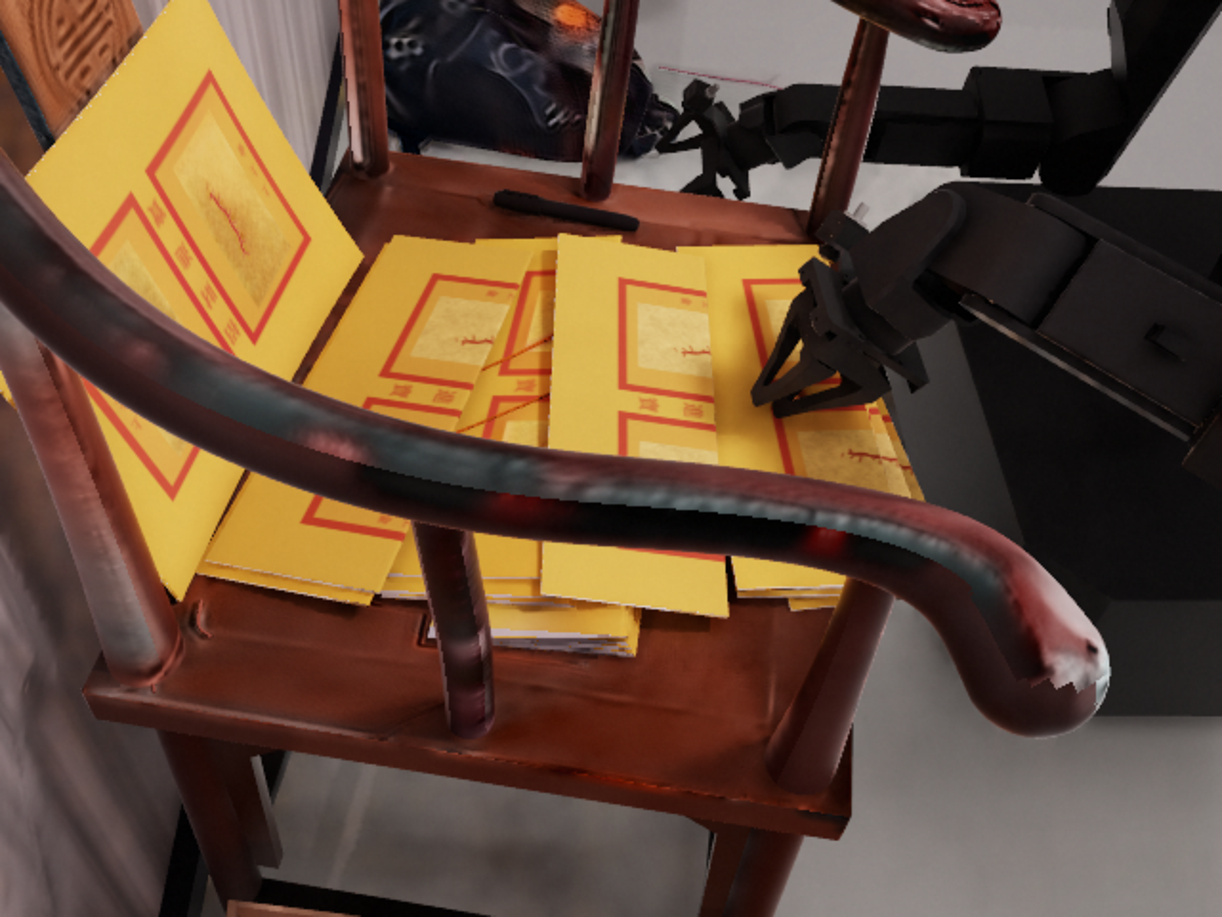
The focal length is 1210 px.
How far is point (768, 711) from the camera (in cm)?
73.1
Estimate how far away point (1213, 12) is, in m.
1.173
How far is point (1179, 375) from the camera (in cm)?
65.8
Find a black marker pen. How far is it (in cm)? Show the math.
Pixel: (583, 216)
Endpoints: (540, 206), (639, 225)
Size in pixels = √((639 - 540)² + (225 - 206)²) = 101 px
Actual size ≈ 8.4 cm
Depth = focal length · actual size / size in pixels = 1210 · 8.4 / 101 = 100.6 cm
